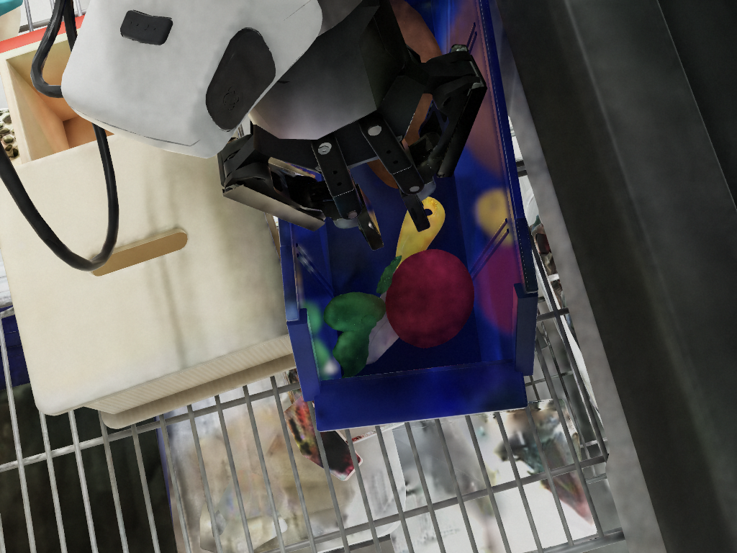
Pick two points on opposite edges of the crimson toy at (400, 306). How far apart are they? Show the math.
Actual span ~ 9.8 cm
Endpoints: (337, 330), (472, 280)
Span in the image = sqrt((472 - 337)**2 + (330 - 280)**2) = 144 px
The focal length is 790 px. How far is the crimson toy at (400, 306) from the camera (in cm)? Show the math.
Depth = focal length * actual span / span in the image = 790 * 9.8 / 144 = 53.8 cm
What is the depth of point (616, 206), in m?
0.261
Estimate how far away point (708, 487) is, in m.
0.236
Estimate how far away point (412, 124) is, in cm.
53.4
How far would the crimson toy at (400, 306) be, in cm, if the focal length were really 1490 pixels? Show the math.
Depth = focal length * actual span / span in the image = 1490 * 9.8 / 144 = 101.4 cm
